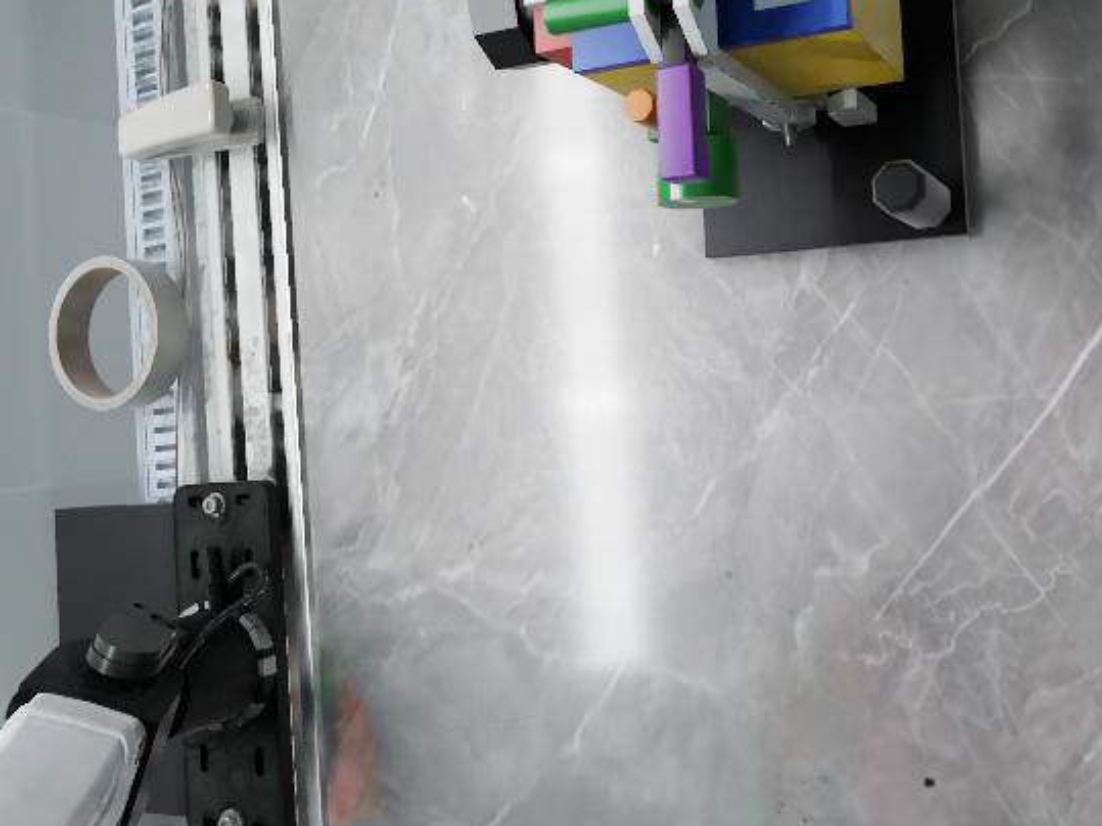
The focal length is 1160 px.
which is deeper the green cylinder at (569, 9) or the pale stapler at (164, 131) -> I'd go with the pale stapler.
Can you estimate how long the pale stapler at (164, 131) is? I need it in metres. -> Roughly 0.092m at its longest.
